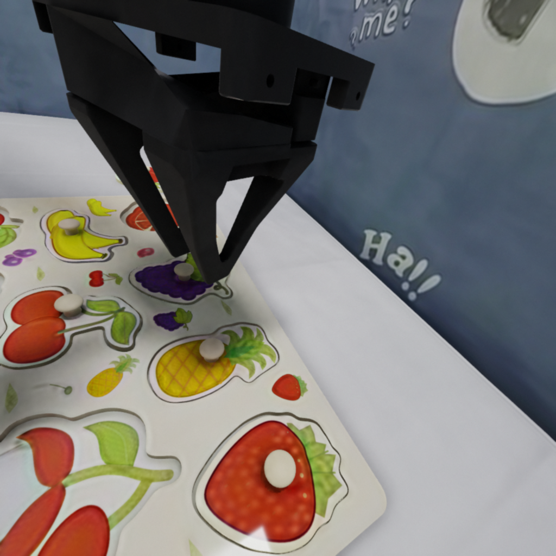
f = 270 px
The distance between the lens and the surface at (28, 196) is twenty-four centimetres.
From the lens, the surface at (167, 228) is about fourteen centimetres away.
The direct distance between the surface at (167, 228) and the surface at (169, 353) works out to seven centimetres.
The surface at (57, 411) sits eleven centimetres from the camera.
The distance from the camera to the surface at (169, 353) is fourteen centimetres.
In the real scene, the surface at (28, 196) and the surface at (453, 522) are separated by thirty-seven centimetres, point to point.
